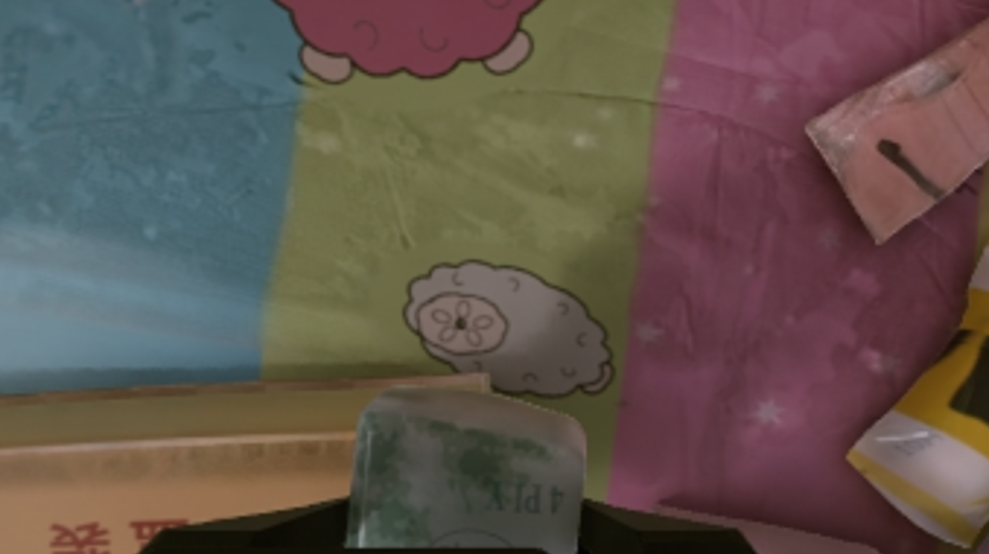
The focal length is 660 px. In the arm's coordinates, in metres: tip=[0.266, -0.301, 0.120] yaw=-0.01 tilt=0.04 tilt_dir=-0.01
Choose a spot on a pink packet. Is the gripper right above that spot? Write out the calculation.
Pink packet: at (926, 118)
Where the gripper would land: (462, 438)
Gap right in the image ≈ 0.164 m
Gap up in the image ≈ 0.116 m
Image right, in the arm's axes = (cos(yaw), sin(yaw)) = (cos(-0.01), sin(-0.01)) = (1.000, -0.010)
Image up, in the arm's axes = (-sin(yaw), cos(yaw)) = (0.010, 1.000)
Move = gap right × image right + gap up × image up = 0.164 × (1.000, -0.010) + 0.116 × (0.010, 1.000) = (0.165, 0.114) m
New position = tip + move = (0.266, -0.301) + (0.165, 0.114) = (0.431, -0.187) m
Length of the move = √(0.165² + 0.114²) = 0.201 m
Lined up (within 0.02 m)? 0.201 ≥ 0.02, so no
